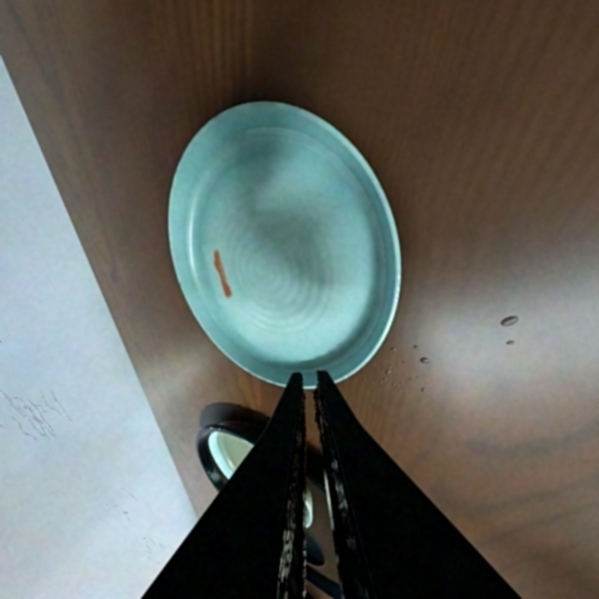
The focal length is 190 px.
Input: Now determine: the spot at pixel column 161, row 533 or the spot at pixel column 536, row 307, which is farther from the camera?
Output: the spot at pixel column 161, row 533
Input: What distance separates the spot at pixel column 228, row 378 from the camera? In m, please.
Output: 0.253 m
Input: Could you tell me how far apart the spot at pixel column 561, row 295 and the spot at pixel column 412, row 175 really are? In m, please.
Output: 0.087 m
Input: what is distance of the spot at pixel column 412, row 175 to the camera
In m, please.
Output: 0.095 m
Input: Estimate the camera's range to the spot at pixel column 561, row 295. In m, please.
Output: 0.088 m
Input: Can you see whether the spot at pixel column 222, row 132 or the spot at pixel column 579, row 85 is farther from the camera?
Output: the spot at pixel column 222, row 132
